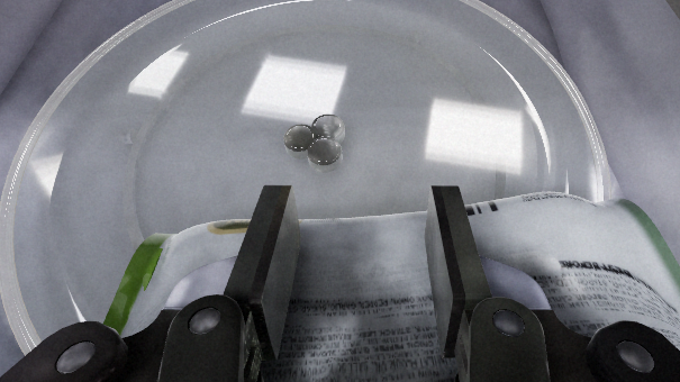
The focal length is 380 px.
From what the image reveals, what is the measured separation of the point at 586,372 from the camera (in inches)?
2.38

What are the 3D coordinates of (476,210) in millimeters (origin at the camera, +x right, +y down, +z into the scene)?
(43, 6, 118)

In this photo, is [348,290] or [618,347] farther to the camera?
[348,290]

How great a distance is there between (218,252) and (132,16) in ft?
0.61

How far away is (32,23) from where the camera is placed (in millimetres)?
211

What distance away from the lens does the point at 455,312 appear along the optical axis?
0.240ft

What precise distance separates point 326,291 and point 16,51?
0.688 ft

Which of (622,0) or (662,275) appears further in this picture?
(622,0)

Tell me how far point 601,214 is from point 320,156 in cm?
10.9

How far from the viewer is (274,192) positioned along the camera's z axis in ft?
0.33

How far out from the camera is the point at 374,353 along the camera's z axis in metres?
0.09

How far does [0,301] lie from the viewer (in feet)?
0.48

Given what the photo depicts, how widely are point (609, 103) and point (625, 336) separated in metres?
0.13

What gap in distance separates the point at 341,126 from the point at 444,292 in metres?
0.11

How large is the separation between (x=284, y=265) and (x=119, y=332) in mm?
51

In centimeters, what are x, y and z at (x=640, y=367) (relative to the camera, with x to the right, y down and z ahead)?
(4.5, 2.7, 5.4)

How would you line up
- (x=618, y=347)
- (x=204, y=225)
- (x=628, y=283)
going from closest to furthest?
(x=618, y=347)
(x=628, y=283)
(x=204, y=225)

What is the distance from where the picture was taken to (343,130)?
179mm

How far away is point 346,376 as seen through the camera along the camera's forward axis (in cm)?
8.7

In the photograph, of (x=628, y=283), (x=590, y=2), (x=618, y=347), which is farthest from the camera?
(x=590, y=2)

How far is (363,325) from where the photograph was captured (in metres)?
0.10

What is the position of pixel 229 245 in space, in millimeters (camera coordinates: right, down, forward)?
(-32, 16, 117)

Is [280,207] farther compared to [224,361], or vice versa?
[280,207]
